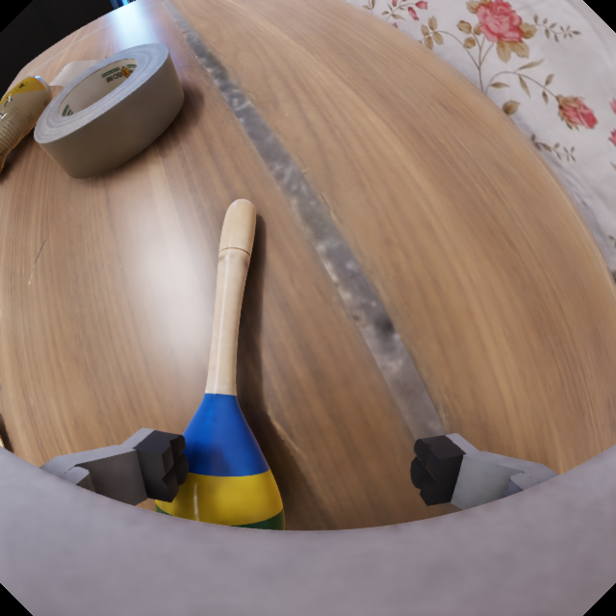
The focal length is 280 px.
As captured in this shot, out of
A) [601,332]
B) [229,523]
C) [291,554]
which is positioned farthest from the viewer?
[601,332]

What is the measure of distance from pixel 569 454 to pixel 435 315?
0.532 ft

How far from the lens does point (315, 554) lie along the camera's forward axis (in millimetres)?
27

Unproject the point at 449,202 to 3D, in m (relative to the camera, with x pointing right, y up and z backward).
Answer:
(0.096, 0.071, -0.167)

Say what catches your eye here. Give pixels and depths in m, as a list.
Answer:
- grey duct tape [80,123]: 0.119 m

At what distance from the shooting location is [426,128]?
185mm

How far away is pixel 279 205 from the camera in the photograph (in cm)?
16.0

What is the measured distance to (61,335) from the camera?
136mm

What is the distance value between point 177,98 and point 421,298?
0.24 m

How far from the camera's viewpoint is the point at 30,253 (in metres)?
0.15

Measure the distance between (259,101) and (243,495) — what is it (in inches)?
10.02

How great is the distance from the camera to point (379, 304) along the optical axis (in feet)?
0.48

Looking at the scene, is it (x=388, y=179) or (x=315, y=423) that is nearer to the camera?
(x=315, y=423)

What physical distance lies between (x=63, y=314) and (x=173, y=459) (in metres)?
0.14

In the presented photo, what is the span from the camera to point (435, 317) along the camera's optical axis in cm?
14.7

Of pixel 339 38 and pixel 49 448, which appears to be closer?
pixel 49 448

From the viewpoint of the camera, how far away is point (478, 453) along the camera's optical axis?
0.210 ft

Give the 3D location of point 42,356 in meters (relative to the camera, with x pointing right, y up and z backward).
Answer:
(-0.181, -0.033, -0.132)
